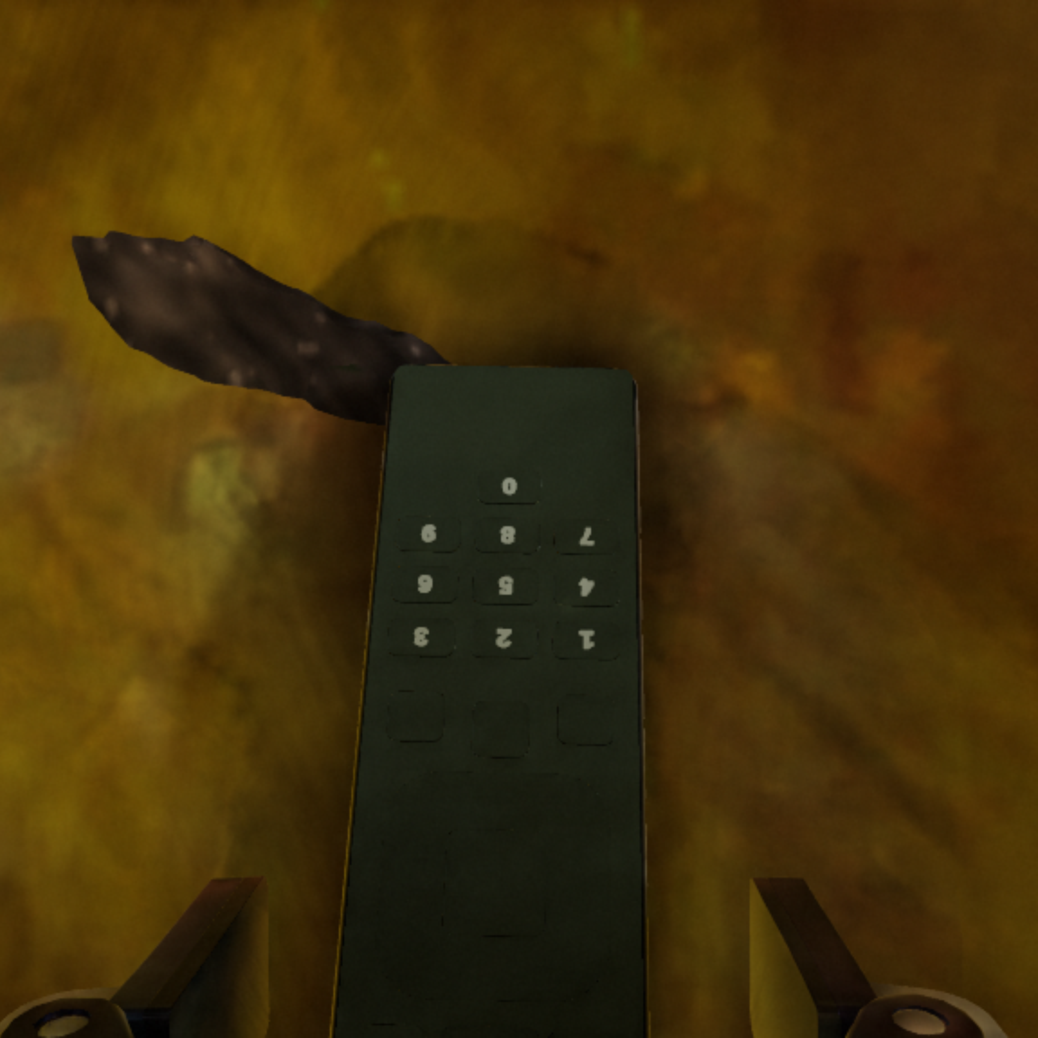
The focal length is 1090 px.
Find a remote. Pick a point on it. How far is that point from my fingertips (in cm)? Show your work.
Where the fingertips would meet: at (509, 929), depth ≈ 15.3 cm
Remote: at (530, 833), depth ≈ 16.2 cm
Forward = object depth − fingertip depth = 16.2 − 15.3 = 0.9 cm
Right of the fingertips ≈ 0.3 cm
Down from the fingertips ≈ -1.1 cm
Total distance = √(forward² + right² + down²) = √(0.9² + 0.3² + (-1.1)²) = 1.5 cm
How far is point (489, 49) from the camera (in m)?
0.179
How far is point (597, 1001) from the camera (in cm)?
15.3
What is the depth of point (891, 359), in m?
0.190
